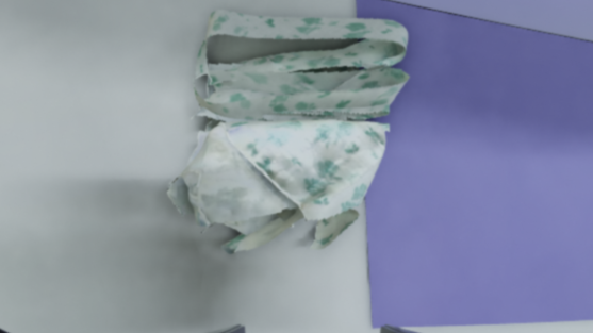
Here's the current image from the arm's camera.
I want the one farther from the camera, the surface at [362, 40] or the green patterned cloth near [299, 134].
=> surface at [362, 40]
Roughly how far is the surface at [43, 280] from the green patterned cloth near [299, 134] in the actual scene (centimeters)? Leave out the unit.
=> 27.4
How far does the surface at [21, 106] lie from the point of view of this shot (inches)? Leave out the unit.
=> 10.4
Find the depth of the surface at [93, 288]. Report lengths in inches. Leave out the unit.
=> 10.9
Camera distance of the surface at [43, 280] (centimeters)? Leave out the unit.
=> 27.8
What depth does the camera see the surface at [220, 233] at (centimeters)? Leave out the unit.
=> 26.4
